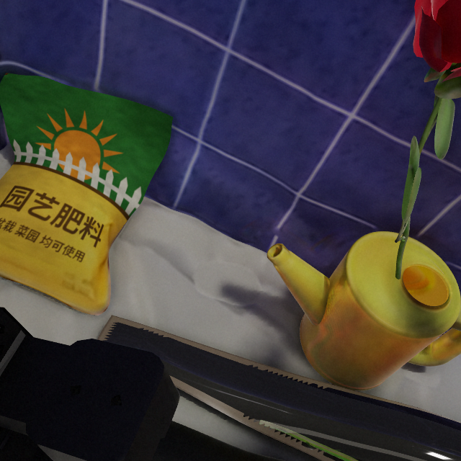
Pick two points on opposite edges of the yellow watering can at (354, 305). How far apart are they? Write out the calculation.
Real size ~ 14.0 cm
Endpoints: (300, 327), (450, 269)
Size in pixels = sqrt((450 - 300)**2 + (327 - 269)**2) = 161 px
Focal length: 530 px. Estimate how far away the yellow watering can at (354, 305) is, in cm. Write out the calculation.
Depth = focal length * real size / size in pixels = 530 * 14.0 / 161 = 46.1 cm
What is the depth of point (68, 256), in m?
0.48
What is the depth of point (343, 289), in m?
0.42
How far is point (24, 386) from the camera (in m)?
0.22
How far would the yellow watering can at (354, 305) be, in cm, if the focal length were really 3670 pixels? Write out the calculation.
Depth = focal length * real size / size in pixels = 3670 * 14.0 / 161 = 319.1 cm
